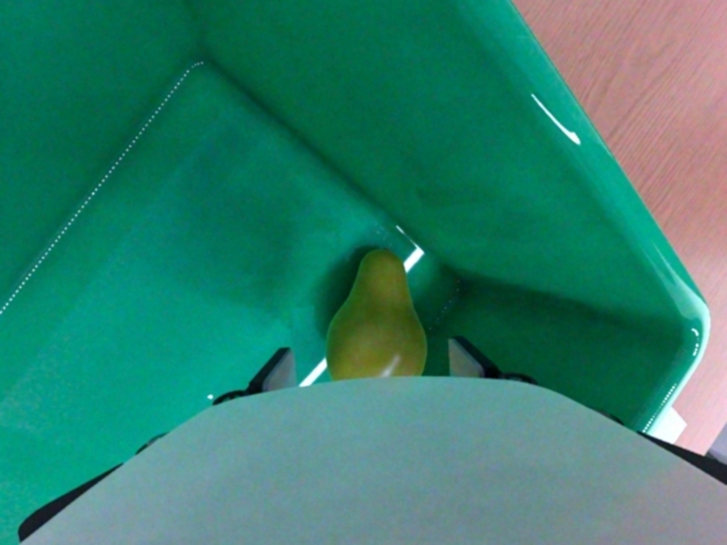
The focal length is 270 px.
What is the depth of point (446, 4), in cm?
6.5
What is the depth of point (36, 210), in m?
0.13
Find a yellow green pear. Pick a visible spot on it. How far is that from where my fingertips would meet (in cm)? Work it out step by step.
Where the fingertips would meet: at (372, 361), depth: about 15.1 cm
Yellow green pear: at (390, 324), depth: about 14.7 cm
Ahead = object depth - fingertip depth = 14.7 - 15.1 = -0.4 cm
Right of the fingertips: about 1.0 cm
Down from the fingertips: about -2.2 cm
Distance = sqrt(ahead^2 + right^2 + down^2) = sqrt((-0.4)^2 + 1.0^2 + (-2.2)^2) = 2.4 cm
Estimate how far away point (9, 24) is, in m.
0.08
